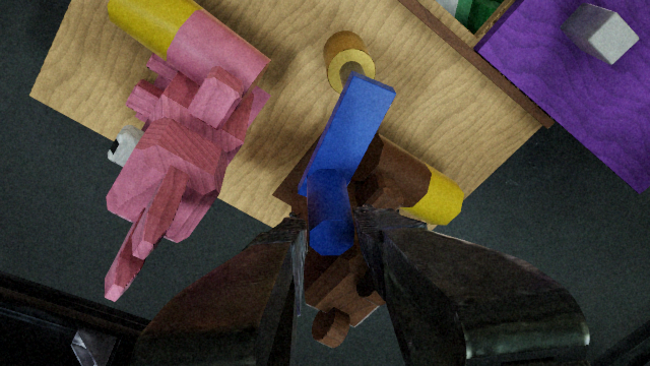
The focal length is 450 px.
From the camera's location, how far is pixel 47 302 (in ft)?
1.065

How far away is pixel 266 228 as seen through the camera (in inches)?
12.46

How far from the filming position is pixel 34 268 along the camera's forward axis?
1.062 feet

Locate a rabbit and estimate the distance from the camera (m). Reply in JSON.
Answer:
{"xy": [150, 193], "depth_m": 0.142}

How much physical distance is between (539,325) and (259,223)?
0.256 m

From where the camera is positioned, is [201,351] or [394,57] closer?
[201,351]

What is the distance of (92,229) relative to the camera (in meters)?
0.308

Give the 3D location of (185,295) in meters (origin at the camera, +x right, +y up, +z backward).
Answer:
(-0.028, -0.022, -0.088)

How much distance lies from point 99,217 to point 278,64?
7.10 inches

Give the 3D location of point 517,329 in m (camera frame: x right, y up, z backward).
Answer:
(0.030, -0.023, -0.071)

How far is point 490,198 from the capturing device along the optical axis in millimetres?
314

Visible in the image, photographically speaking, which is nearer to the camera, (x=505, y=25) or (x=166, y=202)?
(x=166, y=202)

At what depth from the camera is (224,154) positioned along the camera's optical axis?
0.541 ft

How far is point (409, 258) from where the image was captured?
0.095 meters

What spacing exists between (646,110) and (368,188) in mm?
152

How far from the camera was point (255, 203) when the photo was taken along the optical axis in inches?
9.82

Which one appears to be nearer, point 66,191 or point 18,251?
point 66,191

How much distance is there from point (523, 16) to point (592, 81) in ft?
0.168
